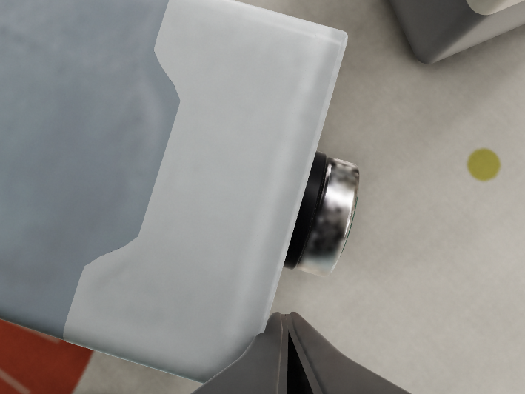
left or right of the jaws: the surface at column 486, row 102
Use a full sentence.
In this image, the surface at column 486, row 102 sits on the gripper's right.
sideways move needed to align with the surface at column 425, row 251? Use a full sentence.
Laterally, the surface at column 425, row 251 lies away from the gripper tips by 48 millimeters to the right.
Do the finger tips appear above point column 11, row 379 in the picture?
Yes.
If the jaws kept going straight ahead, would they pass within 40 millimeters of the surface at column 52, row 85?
No
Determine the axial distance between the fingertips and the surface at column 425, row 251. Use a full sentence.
Along where the gripper points, the separation between its tips and the surface at column 425, row 251 is 43 millimeters.
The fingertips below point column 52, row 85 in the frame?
Yes.
